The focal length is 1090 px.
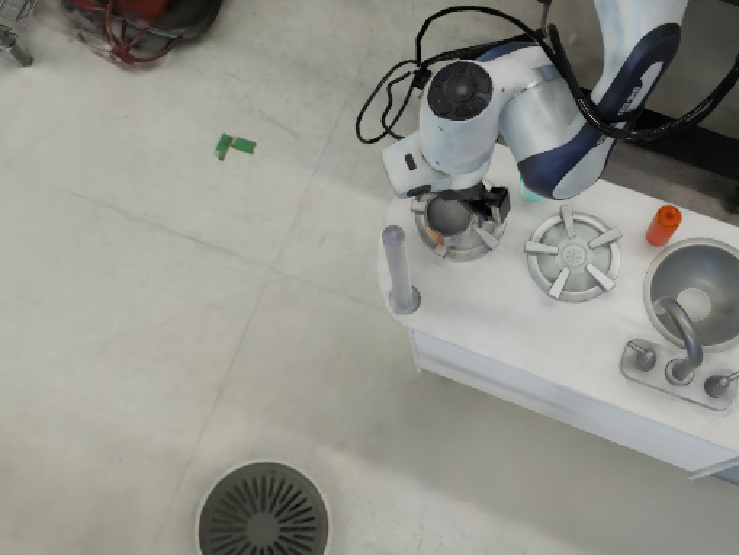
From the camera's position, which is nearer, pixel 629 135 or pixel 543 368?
pixel 629 135

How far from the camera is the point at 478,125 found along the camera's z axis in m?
1.164

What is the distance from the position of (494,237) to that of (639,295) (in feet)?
0.717

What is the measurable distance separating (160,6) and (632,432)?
114.3 centimetres

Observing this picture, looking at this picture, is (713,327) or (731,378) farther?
(713,327)

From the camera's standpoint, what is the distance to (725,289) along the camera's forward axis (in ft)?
5.115

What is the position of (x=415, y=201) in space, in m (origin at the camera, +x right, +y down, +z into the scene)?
(0.066, -0.108, 1.550)

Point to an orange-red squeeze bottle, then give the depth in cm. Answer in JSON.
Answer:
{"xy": [661, 231], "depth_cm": 146.6}

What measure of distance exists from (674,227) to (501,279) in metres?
0.249

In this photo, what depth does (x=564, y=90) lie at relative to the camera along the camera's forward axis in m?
1.193

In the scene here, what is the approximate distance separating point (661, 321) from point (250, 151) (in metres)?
0.903

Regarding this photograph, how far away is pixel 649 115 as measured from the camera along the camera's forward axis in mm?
1962

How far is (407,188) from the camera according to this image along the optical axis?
1287 millimetres

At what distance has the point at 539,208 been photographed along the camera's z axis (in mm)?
1560

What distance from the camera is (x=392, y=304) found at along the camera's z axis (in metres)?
1.540

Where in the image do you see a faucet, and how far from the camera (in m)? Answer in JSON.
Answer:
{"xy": [693, 346], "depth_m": 1.340}

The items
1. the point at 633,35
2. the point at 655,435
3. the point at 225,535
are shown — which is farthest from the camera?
the point at 225,535

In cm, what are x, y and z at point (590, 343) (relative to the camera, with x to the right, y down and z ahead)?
(30.6, 9.2, 150.8)

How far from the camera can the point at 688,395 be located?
146.5cm
